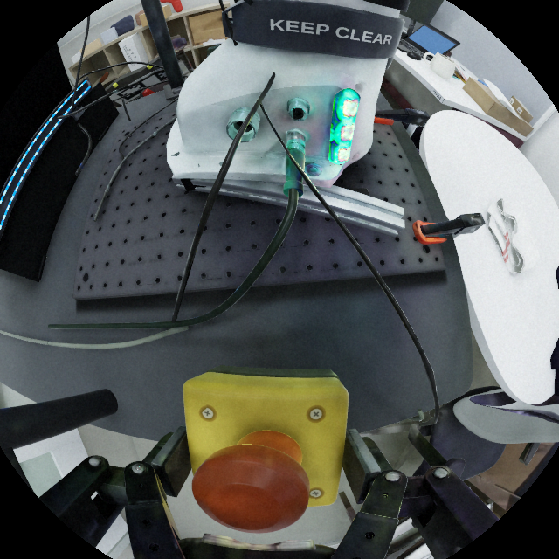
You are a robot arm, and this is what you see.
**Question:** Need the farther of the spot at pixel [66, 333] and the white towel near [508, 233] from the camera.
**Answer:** Checking the spot at pixel [66, 333] against the white towel near [508, 233], the farther from the camera turns out to be the white towel near [508, 233].

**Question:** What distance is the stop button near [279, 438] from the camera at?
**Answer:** The stop button near [279, 438] has a depth from the camera of 2.8 inches.

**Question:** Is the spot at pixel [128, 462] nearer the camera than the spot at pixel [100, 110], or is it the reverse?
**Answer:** Between the spot at pixel [128, 462] and the spot at pixel [100, 110], the lens is nearest to the spot at pixel [100, 110].

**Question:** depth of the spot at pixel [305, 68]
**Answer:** From the lens, the spot at pixel [305, 68] is about 3.8 inches away.

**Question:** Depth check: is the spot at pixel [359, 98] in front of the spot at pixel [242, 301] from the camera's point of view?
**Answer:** yep

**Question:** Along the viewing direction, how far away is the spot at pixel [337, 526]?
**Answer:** The z-distance from the camera to the spot at pixel [337, 526] is 27.4 inches.

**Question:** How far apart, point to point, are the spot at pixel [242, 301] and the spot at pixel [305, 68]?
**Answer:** As the crow flies, the spot at pixel [242, 301] to the spot at pixel [305, 68] is 7.8 inches.

